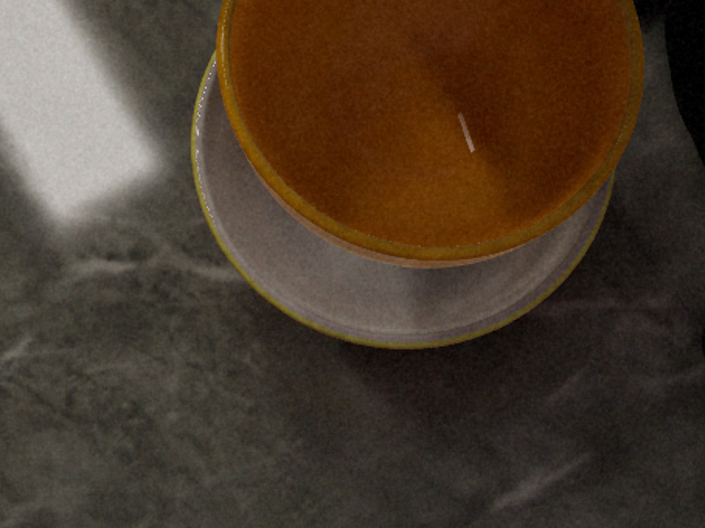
What's the depth to the surface at (597, 106)? (in centimetres) Leave out the unit.
Answer: 70.7
What depth would a depth sensor at the camera report for the surface at (583, 508)? (in centimetres) Leave out the unit.
Answer: 75.9
How far is the surface at (423, 238) from me, looking through this camera? (in centimetres) Leave out the unit.
Answer: 70.6
What depth would a depth sensor at the camera report for the surface at (452, 317)? (in centimetres) Leave out the unit.
Answer: 73.8
Looking at this photo, what's the depth of the surface at (685, 142)? (in centimetres) Leave out the unit.
Answer: 78.9
